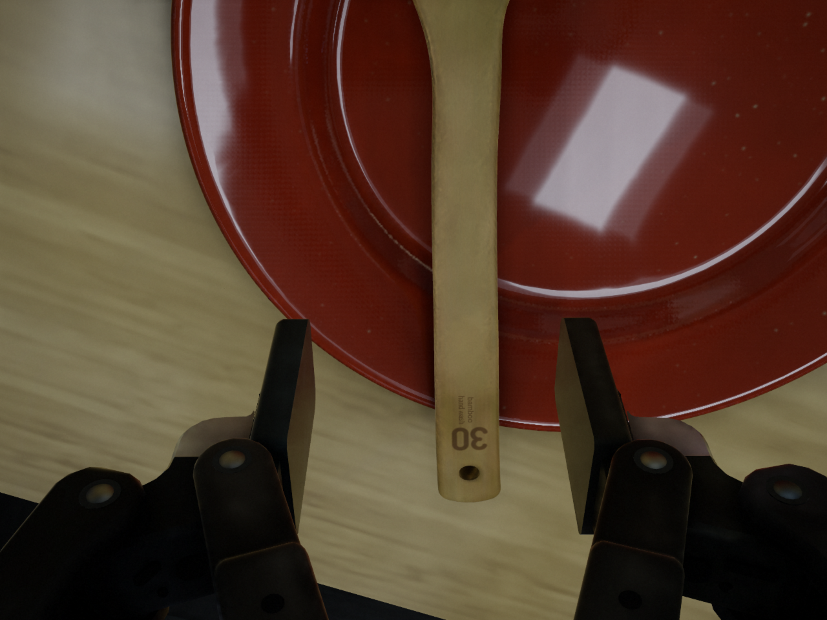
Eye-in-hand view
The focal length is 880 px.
What's the left-right separation from the fingertips to the surface at (103, 57) (cm)? Use a full sentence. Lining my fingers up with the surface at (103, 57) takes a sideways move of 10 centimetres left.
Please check if the fingers are aligned to the wooden slotted spatula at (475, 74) within 4 centimetres. Write 1 for yes and 0 for no. 1
What's the forward offset of the surface at (103, 57) from the fingertips along the tool axis (cm)? Use a full sentence. The forward distance from the fingertips along the gripper's pointing direction to the surface at (103, 57) is 13 centimetres.
Fingertip proximity: the surface at (318, 28) or the surface at (367, 507)? Use a full sentence. Weighing the surface at (318, 28) against the surface at (367, 507), the one closer to the hand is the surface at (318, 28).
Would the wooden slotted spatula remain out ahead of the end effector after it moves 5 centimetres forward? Write 1 for yes and 0 for no. 1
